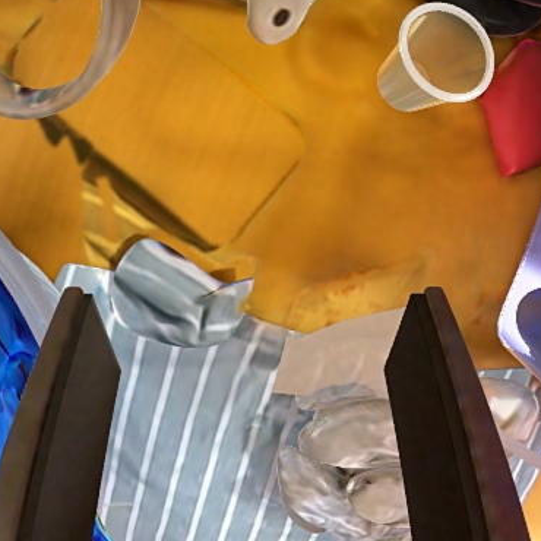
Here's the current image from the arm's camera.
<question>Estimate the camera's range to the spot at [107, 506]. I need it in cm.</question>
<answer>26.3 cm</answer>
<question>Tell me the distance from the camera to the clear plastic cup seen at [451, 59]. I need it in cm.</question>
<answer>22.1 cm</answer>
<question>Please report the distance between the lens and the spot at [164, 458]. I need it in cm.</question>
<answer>26.2 cm</answer>
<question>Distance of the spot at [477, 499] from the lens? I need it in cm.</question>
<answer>6.1 cm</answer>
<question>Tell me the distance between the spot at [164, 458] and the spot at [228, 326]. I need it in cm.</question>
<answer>9.5 cm</answer>
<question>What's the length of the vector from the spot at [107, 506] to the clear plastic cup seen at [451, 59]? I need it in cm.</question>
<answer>33.8 cm</answer>
